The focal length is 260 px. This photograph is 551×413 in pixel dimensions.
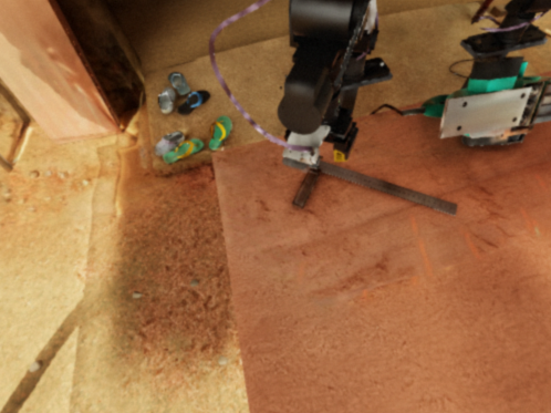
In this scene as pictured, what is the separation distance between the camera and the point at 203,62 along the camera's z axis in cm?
170.9

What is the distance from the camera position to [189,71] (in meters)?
1.694

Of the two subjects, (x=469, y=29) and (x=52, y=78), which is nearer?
(x=52, y=78)

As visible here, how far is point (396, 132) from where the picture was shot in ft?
2.028

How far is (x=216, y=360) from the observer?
41.14 inches

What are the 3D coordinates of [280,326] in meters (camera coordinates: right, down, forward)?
(0.008, 0.195, 0.423)

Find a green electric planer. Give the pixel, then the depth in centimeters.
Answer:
[501, 119], 51.8 centimeters

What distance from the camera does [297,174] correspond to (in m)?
0.583

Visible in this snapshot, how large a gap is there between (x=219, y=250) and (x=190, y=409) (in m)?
0.619

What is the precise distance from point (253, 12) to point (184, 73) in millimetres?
778

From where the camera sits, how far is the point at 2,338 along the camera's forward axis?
115.3cm

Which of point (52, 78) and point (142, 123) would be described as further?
point (142, 123)

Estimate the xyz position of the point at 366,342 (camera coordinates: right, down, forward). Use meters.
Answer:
(0.141, 0.210, 0.400)

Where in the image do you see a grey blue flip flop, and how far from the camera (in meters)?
(182,90), 1.625 meters

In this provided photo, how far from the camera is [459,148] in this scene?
0.581 meters

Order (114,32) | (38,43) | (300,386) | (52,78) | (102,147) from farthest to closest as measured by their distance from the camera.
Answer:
(102,147)
(114,32)
(52,78)
(38,43)
(300,386)

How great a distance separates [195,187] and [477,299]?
132.2cm

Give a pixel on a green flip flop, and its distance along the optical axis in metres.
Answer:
[176,153], 1.461 metres

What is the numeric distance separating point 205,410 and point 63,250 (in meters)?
1.047

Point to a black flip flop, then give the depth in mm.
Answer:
(186, 107), 1572 mm

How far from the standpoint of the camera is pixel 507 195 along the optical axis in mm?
515
